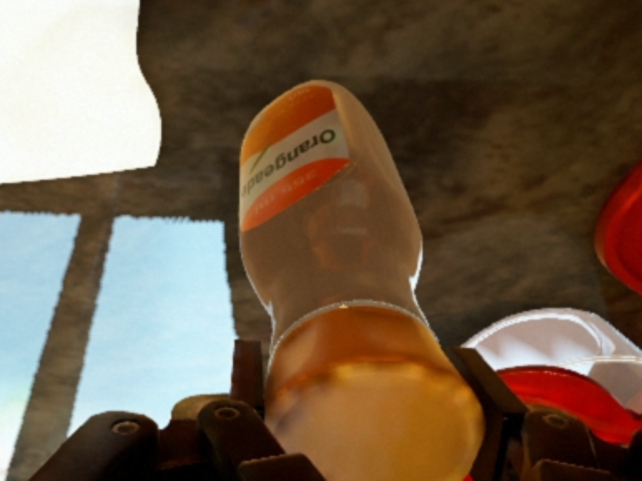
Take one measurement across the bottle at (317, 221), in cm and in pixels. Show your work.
Actual span ≈ 5.5 cm
Endpoints: (239, 234), (412, 206)
Span in the image = √((412 - 239)² + (234 - 206)²) = 175 px
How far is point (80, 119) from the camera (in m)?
0.337
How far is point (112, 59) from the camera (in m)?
0.317
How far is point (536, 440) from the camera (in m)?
0.115
